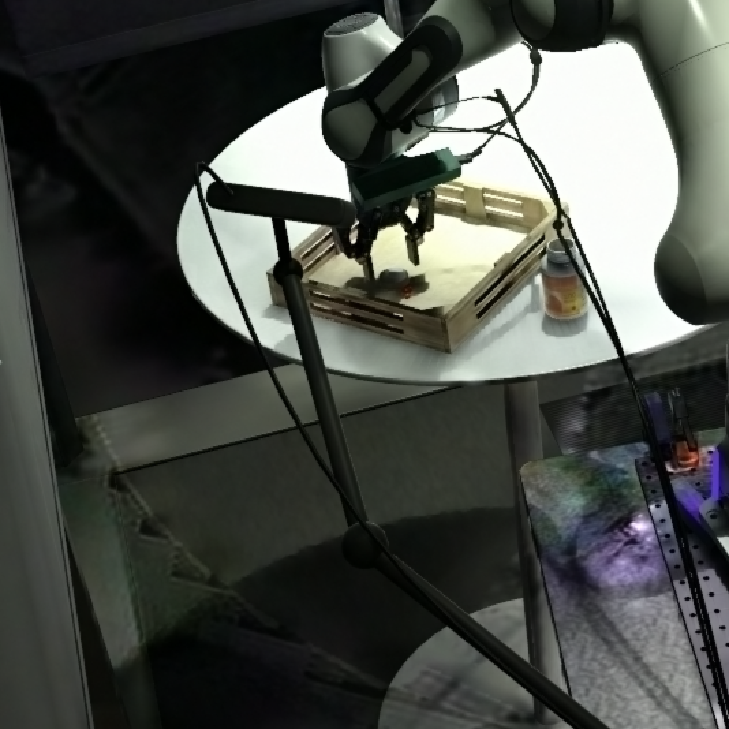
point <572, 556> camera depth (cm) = 218
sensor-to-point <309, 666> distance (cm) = 355
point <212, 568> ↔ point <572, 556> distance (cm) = 172
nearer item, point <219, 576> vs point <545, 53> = point <545, 53>
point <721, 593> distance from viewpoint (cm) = 208
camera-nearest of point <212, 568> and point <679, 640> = point <679, 640>
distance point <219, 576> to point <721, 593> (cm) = 183
